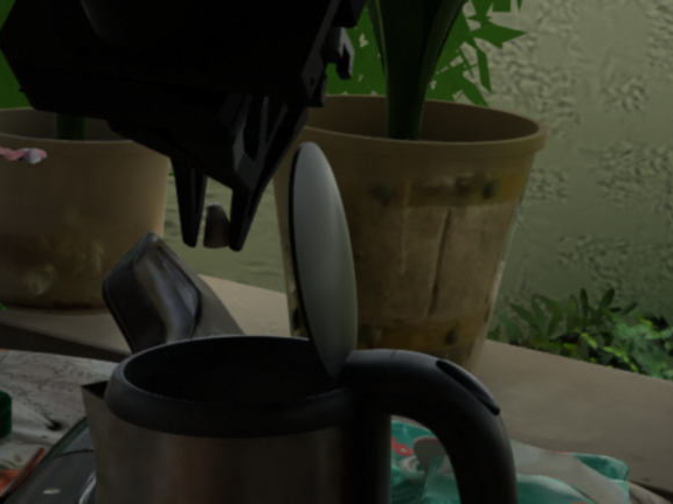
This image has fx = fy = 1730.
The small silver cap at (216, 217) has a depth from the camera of 78 centimeters.
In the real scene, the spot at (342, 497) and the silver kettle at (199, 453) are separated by 7 centimeters, point to point.
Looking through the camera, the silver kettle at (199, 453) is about 72 centimeters away.
